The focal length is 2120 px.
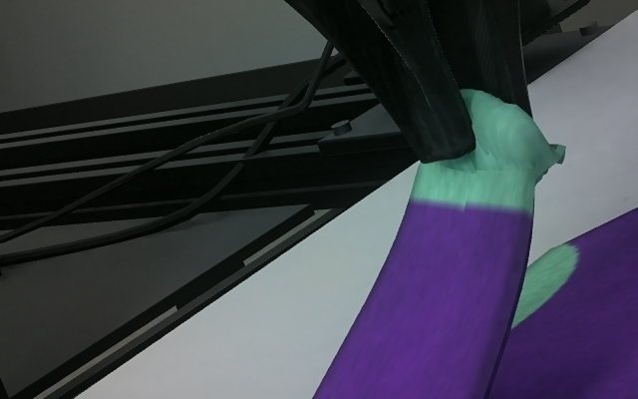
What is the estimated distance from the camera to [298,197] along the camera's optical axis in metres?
1.03

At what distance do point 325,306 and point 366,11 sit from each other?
0.637ft

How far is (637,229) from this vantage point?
2.207 ft

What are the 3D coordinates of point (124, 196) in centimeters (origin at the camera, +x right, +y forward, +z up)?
(-10.4, 112.9, 0.2)

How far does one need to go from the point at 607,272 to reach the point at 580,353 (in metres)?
0.06

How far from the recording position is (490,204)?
0.55m

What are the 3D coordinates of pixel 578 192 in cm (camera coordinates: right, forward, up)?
(9.2, 75.1, 0.3)

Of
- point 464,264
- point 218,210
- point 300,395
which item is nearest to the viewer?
point 464,264

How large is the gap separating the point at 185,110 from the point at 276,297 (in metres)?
0.47

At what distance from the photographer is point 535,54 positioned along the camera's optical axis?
1.00 m

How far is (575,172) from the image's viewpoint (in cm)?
77.6

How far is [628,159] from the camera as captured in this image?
2.519 ft

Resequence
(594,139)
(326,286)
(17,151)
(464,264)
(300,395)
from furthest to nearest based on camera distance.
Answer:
(17,151)
(594,139)
(326,286)
(300,395)
(464,264)

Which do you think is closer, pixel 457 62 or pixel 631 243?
pixel 457 62

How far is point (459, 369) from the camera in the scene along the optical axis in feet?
1.73

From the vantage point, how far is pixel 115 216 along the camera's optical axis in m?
1.13

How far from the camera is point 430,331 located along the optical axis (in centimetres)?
54.9

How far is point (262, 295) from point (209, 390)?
0.279ft

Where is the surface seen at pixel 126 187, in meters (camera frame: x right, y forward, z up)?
(-0.101, 1.116, 0.007)

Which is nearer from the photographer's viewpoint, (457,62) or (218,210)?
(457,62)

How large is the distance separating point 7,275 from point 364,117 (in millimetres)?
218

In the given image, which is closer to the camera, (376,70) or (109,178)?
(376,70)

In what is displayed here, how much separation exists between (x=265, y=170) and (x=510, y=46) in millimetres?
493
